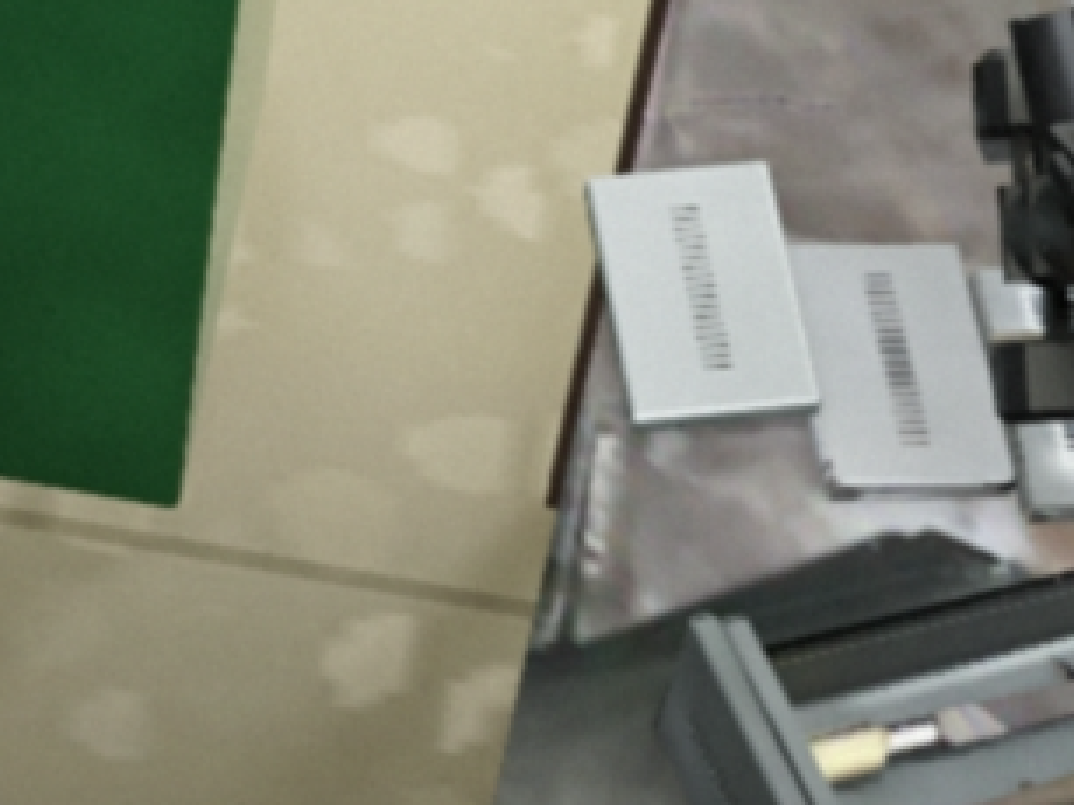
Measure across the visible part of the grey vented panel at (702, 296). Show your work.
Real span ≈ 10.6 cm
Edges: (609, 315), (793, 278)
Span in the image = sqrt((793 - 609)^2 + (315 - 278)^2) = 188 px
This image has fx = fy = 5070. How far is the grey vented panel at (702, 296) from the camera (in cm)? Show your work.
Depth = focal length * real span / span in the image = 5070 * 10.6 / 188 = 285.9 cm
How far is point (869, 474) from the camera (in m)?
2.77
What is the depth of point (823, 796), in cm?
251.3
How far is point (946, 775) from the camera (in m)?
2.66
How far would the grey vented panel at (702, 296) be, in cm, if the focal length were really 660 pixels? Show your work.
Depth = focal length * real span / span in the image = 660 * 10.6 / 188 = 37.2 cm
